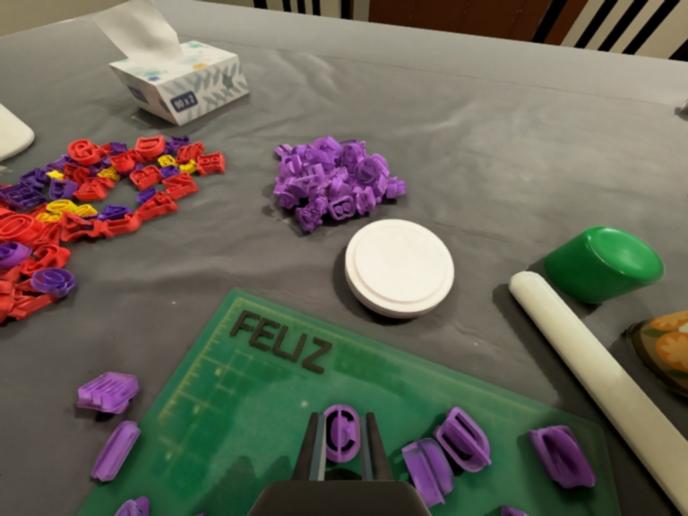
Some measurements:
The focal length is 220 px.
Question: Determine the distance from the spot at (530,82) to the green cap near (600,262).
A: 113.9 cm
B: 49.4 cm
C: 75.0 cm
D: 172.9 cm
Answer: B

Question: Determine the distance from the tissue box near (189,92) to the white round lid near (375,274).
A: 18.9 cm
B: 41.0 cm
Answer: B

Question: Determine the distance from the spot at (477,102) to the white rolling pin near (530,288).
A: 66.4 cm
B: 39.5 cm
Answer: B

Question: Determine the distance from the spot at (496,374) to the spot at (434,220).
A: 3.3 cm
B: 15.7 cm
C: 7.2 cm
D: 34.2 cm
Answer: B

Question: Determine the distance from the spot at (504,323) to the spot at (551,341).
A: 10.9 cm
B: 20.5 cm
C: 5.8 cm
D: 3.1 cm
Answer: D

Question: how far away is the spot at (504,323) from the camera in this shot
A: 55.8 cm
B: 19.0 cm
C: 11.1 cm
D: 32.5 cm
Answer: B

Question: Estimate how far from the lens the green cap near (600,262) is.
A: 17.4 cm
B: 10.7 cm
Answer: A

